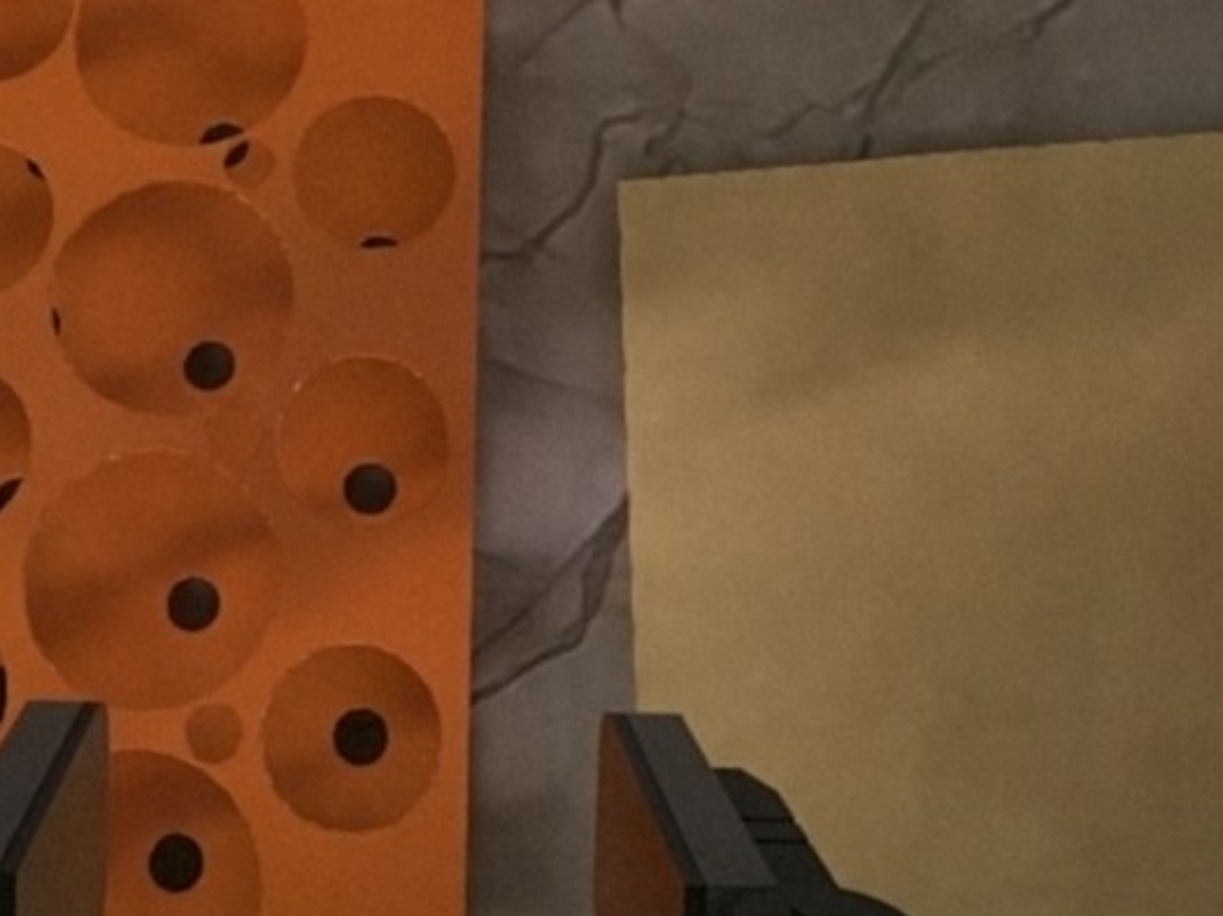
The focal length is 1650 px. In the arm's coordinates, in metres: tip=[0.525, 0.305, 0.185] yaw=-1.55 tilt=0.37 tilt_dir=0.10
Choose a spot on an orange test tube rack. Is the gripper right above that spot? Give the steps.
Orange test tube rack: at (98, 528)
Where the gripper would land: (371, 796)
Error right in the picture: about -0.040 m
Error up in the picture: about 0.036 m
Picture right, in the arm's axes = (cos(yaw), sin(yaw)) = (cos(-1.55), sin(-1.55)) = (0.021, -1.000)
Picture up, in the arm's axes = (-sin(yaw), cos(yaw)) = (1.000, 0.021)
Move = error right * picture right + error up * picture up = -0.040 * (0.021, -1.000) + 0.036 * (1.000, 0.021) = (0.035, 0.041) m
Target = tip + move = (0.525, 0.305) + (0.035, 0.041) = (0.560, 0.346) m
Distance to move = sqrt(0.035^2 + 0.041^2) = 0.054 m
Lined up (within 0.02 m)? 0.054 >= 0.02, so no
